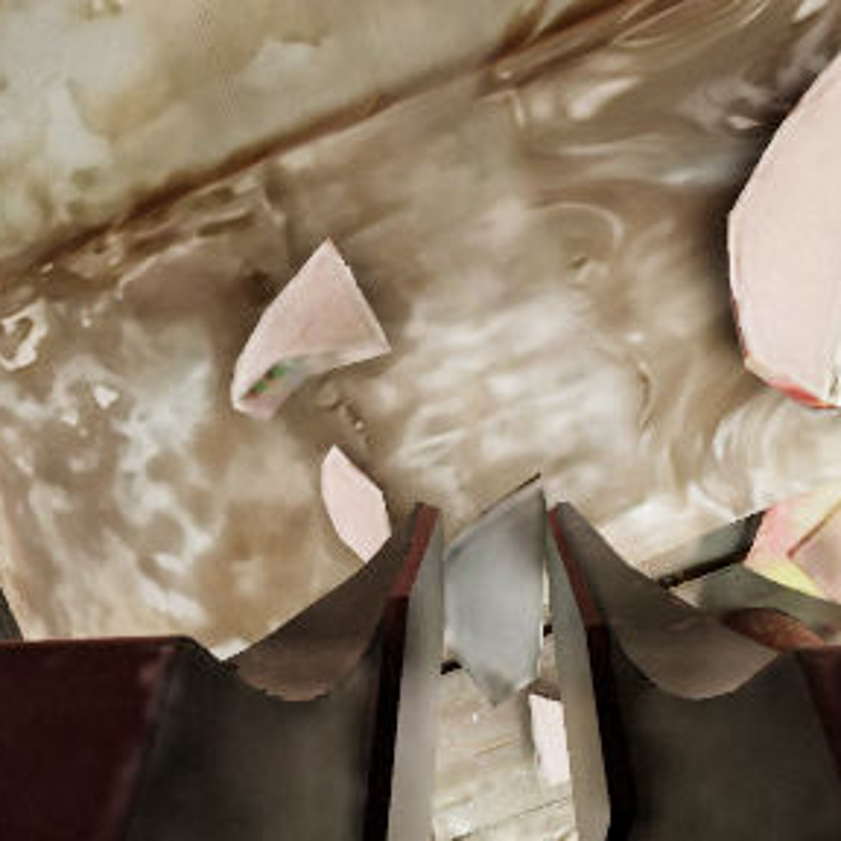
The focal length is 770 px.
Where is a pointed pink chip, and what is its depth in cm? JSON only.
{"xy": [313, 313], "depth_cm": 17.1}
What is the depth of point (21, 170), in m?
0.198
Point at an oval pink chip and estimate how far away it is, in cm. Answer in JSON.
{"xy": [369, 521], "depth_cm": 17.8}
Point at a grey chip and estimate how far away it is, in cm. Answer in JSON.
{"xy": [506, 632], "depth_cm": 14.8}
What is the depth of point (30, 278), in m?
0.188
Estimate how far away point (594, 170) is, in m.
0.176
